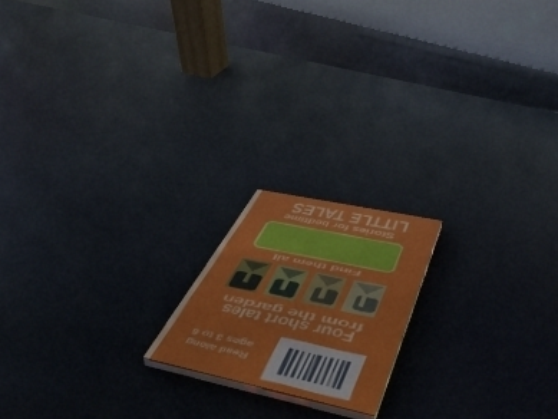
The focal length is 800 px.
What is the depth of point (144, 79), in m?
0.79
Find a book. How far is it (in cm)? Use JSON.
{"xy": [307, 274], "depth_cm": 52.5}
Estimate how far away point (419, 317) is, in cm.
49.8
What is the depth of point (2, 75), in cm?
80.8
